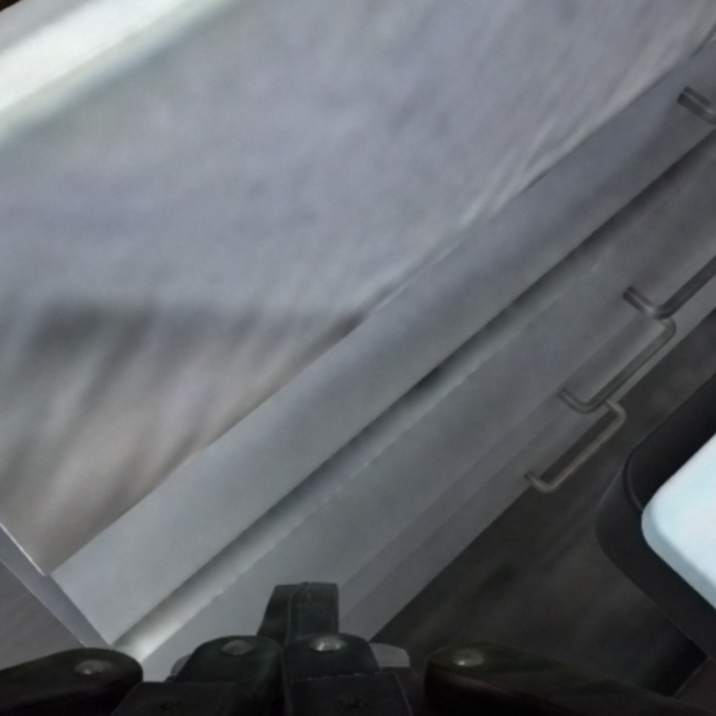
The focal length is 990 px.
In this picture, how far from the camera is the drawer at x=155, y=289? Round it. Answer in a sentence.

The distance from the camera to the drawer at x=155, y=289 comes out to 0.20 m.

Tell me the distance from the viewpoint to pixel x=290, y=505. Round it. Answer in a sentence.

The distance between the lens and pixel x=290, y=505 is 0.41 m.

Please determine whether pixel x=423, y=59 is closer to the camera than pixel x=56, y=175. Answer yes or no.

No

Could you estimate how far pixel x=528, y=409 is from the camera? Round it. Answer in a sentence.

The range from the camera to pixel x=528, y=409 is 0.58 m.

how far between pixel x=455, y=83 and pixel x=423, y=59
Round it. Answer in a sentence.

The direct distance between pixel x=455, y=83 and pixel x=423, y=59 works out to 0.02 m.

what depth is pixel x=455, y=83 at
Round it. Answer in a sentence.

The distance between the lens and pixel x=455, y=83 is 0.24 m.

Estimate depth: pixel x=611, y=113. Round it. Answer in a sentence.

The photo places pixel x=611, y=113 at a depth of 0.33 m.

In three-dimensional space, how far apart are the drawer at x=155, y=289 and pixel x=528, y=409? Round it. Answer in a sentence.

The vector from the drawer at x=155, y=289 to pixel x=528, y=409 has a length of 0.40 m.

